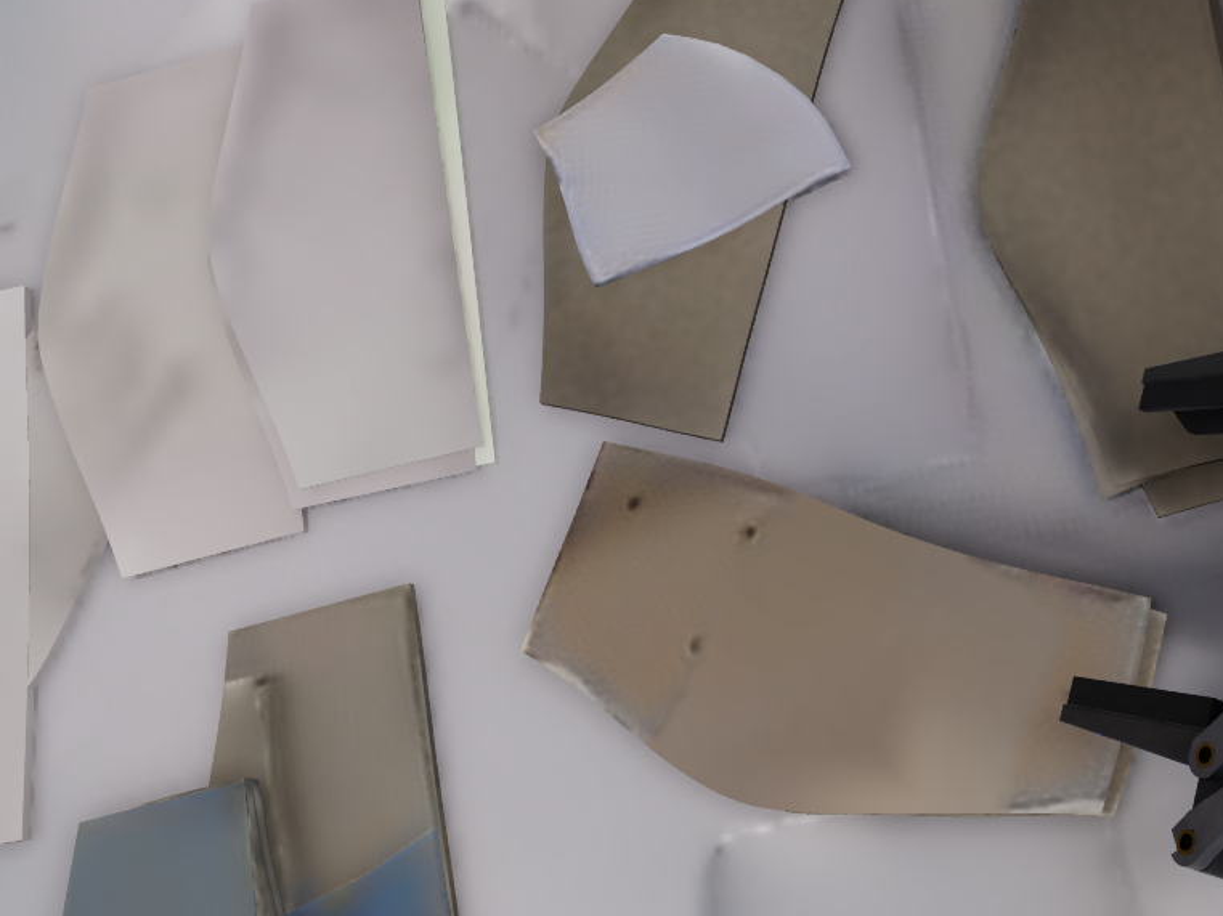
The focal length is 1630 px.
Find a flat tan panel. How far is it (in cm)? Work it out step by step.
Position in the image: (676, 568)
Endpoints: (549, 578), (1118, 753)
Apparent size = sqrt((1118 - 549)^2 + (753 - 578)^2) = 595 px
Real size ≈ 19.1 cm
Depth = focal length * real size / apparent size = 1630 * 19.1 / 595 = 52.3 cm
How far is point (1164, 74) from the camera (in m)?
0.559
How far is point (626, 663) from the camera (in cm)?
52.7
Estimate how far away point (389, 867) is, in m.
0.519
